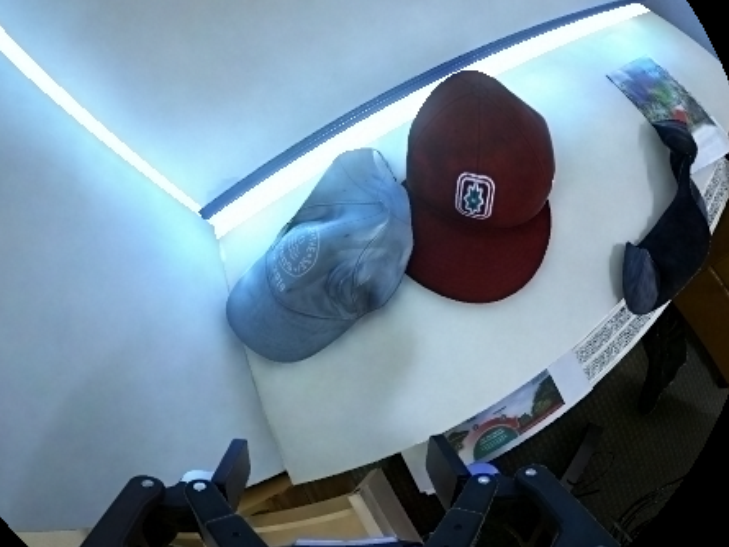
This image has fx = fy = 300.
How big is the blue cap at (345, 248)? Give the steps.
Actual size ≈ 24.7 cm
Endpoints: (261, 355), (397, 183)
Apparent size = √((397 − 261)² + (355 − 183)²) = 219 px
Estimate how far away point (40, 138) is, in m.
0.172
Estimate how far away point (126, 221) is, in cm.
26.1
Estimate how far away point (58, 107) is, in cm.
20.4
